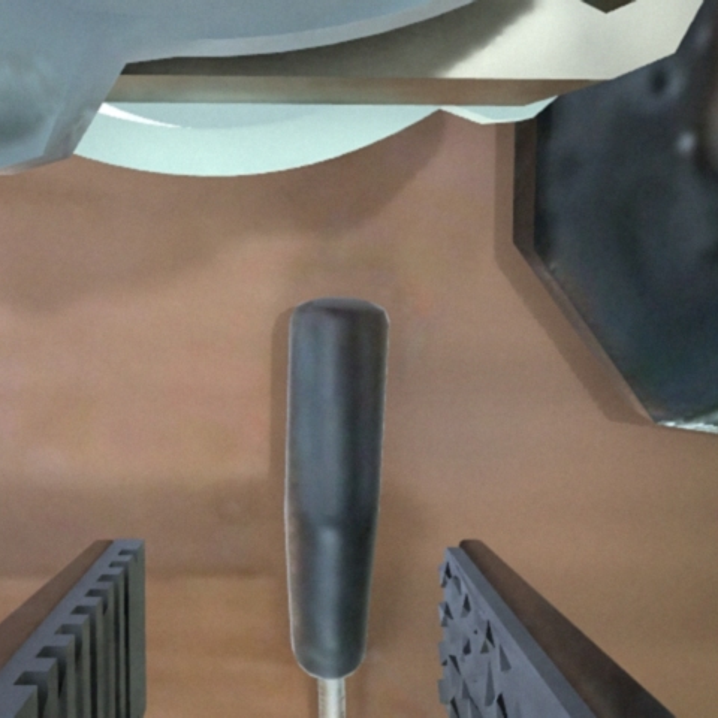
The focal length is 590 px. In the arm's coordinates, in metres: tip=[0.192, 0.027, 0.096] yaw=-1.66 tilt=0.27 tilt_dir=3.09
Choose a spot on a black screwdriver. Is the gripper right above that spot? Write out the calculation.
Black screwdriver: at (343, 379)
Spot straight below the gripper: (287, 495)
Gap right in the image ≈ 0.010 m
Gap up in the image ≈ 0.026 m
Image right, in the arm's axes = (cos(yaw), sin(yaw)) = (cos(-1.66), sin(-1.66)) = (-0.089, -0.996)
Image up, in the arm's axes = (-sin(yaw), cos(yaw)) = (0.996, -0.089)
Move = gap right · image right + gap up · image up = 0.010 · (-0.089, -0.996) + 0.026 · (0.996, -0.089) = (0.025, -0.012) m
Goal = tip + move = (0.192, 0.027) + (0.025, -0.012) = (0.217, 0.015) m
Distance to move = √(0.025² + (-0.012)²) = 0.028 m
Lined up (within 0.02 m)? 0.028 ≥ 0.02, so no
